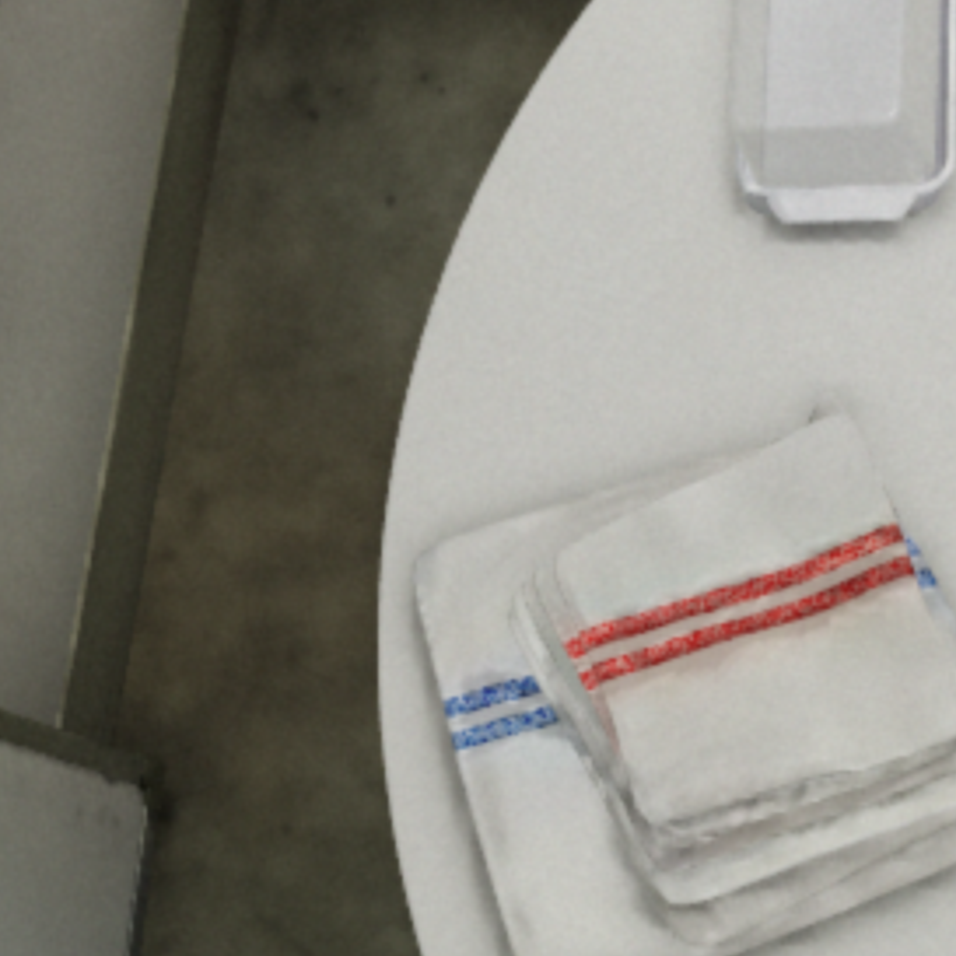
Width-wise, the folded towel at x=779, y=702 comes in at 0.16 metres.
